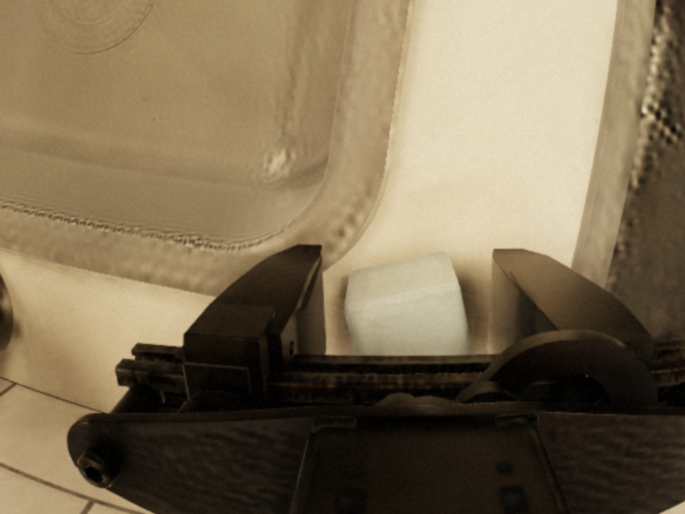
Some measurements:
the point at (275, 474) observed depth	0.07 m
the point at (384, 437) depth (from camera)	0.06 m
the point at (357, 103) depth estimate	0.12 m
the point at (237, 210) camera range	0.16 m
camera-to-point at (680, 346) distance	0.08 m
